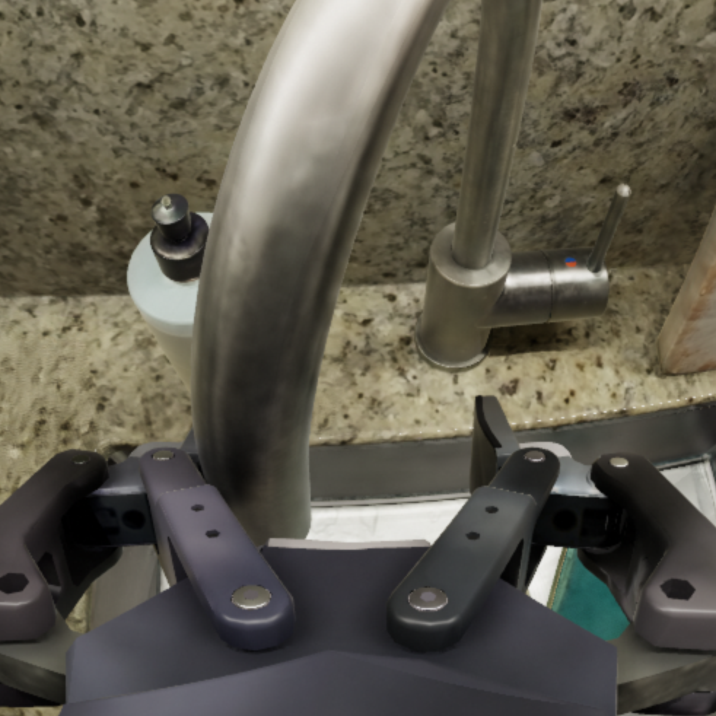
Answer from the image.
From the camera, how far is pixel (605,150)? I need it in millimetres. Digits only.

345

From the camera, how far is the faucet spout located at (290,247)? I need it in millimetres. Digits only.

90

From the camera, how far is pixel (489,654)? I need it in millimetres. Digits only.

84

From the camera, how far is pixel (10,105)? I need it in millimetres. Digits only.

290

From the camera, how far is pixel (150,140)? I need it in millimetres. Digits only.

323

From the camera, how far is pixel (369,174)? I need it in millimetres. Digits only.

92

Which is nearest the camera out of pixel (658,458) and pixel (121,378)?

pixel (121,378)

